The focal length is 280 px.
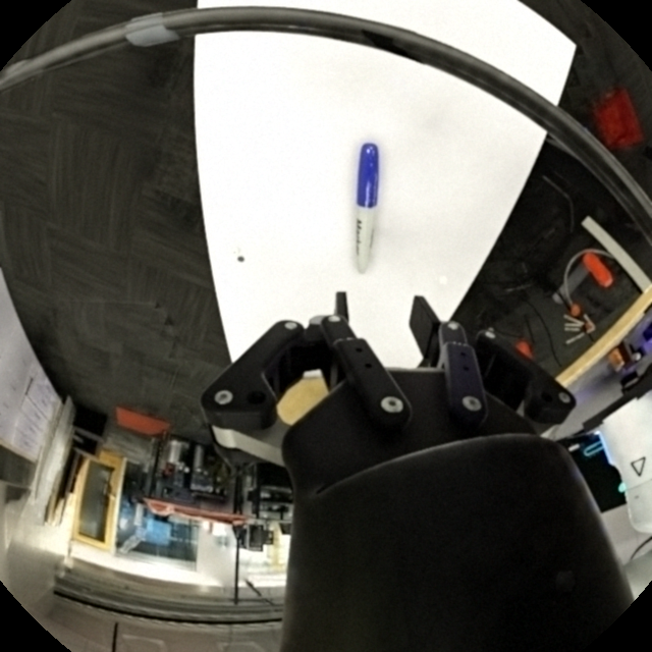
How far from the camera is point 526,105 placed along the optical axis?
0.045 metres

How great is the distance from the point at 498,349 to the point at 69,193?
136.9 centimetres

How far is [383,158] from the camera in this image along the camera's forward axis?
20.1 centimetres

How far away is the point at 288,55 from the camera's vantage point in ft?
0.443

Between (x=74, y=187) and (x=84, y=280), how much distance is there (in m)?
0.540

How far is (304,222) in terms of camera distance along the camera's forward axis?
24.9 centimetres

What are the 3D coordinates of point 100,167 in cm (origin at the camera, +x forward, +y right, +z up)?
(68.0, -80.8, 56.8)

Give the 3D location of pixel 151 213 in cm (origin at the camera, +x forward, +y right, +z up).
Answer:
(86.3, -64.9, 41.8)

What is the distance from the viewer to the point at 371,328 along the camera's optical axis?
369mm

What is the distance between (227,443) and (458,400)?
0.237 feet

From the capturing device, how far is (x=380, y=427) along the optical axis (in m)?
0.071

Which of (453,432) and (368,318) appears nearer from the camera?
(453,432)

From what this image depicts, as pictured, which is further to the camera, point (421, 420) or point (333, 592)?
point (421, 420)

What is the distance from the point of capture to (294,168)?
0.208 metres

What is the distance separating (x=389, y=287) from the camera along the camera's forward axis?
0.313 m

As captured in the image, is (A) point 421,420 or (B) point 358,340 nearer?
(A) point 421,420

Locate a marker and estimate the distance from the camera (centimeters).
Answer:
(364,226), 23.6 centimeters

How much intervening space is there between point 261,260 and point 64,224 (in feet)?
4.153
